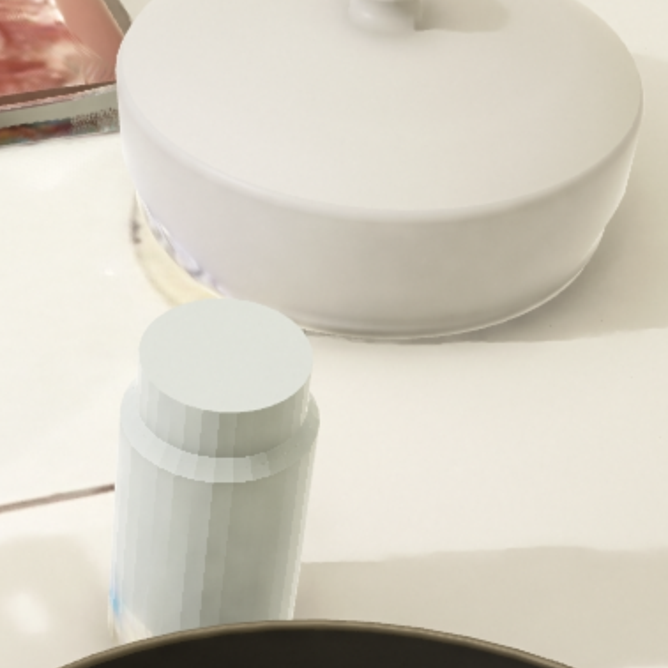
Checking the spot at (x=262, y=645) against the round lidded dish at (x=451, y=281), the one with less depth is the spot at (x=262, y=645).
The spot at (x=576, y=2) sits 909 mm from the camera.
Relative to the camera, the jar at (x=209, y=532) sits at a depth of 675 mm.
